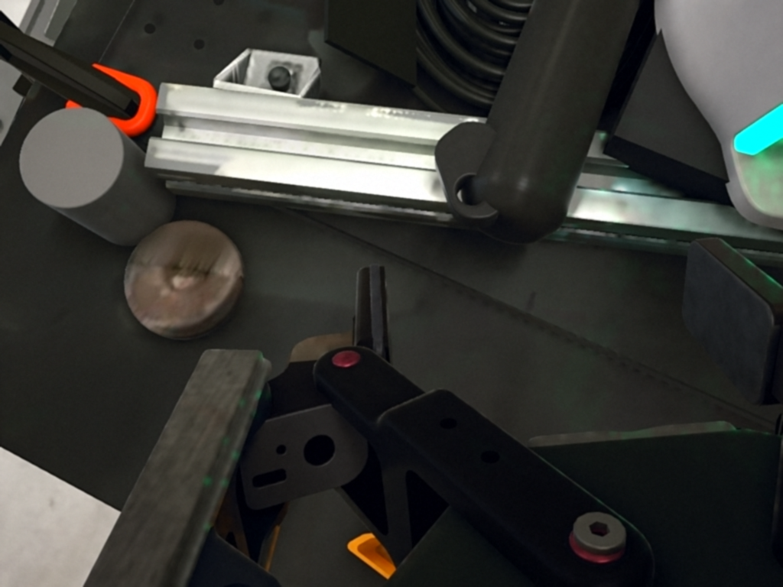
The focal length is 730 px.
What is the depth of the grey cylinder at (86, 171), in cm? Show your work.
True size ≈ 6.9 cm
Endpoints: (36, 123), (150, 233)
Size in the image = sqrt((150 - 36)^2 + (233 - 123)^2) = 158 px
Distance = focal length * true size / size in the image = 730 * 6.9 / 158 = 31.9 cm
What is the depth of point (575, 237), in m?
0.324
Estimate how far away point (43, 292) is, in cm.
35.7
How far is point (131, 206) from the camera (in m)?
0.320
